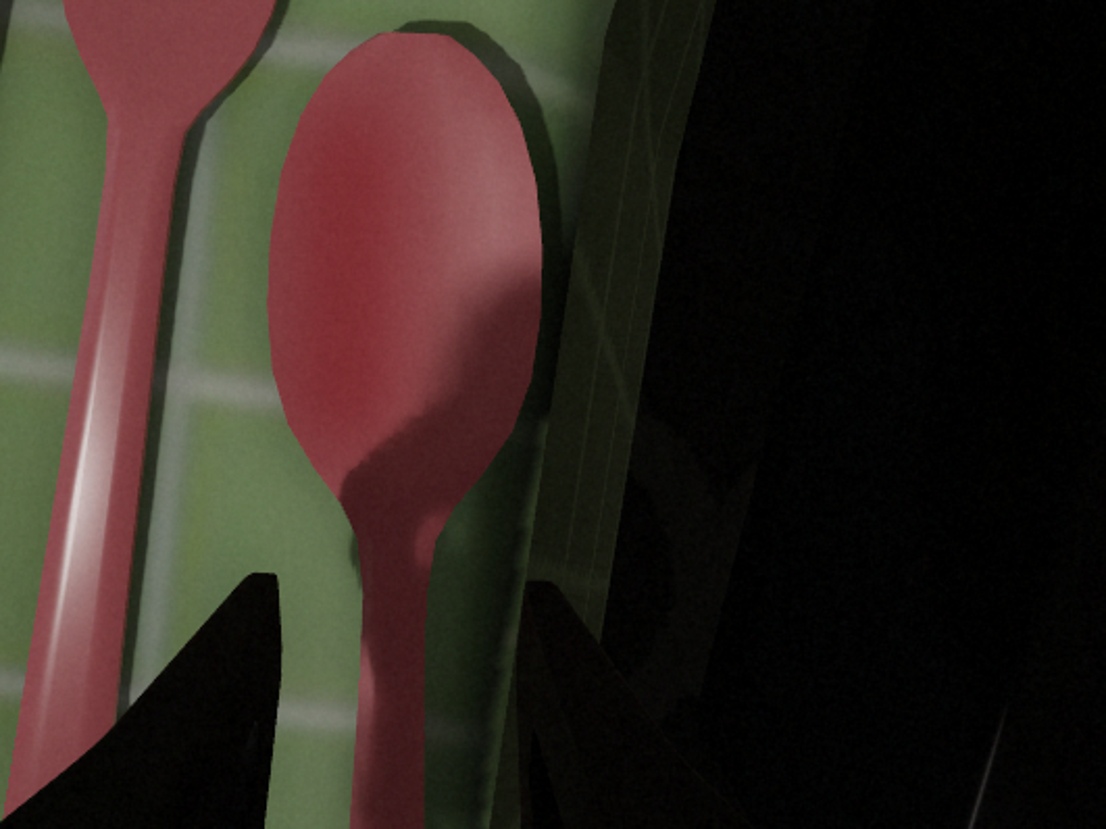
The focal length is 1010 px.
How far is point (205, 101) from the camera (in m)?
0.12
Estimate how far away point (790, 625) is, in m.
0.41
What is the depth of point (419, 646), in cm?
12.7
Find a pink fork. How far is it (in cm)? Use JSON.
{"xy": [163, 44], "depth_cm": 11.7}
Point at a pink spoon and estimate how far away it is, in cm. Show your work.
Location: (396, 146)
Opposite edges: (292, 430), (512, 430)
Apparent size = 512 - 292 = 220 px
Real size ~ 2.7 cm
Depth = focal length * real size / apparent size = 1010 * 2.7 / 220 = 12.4 cm
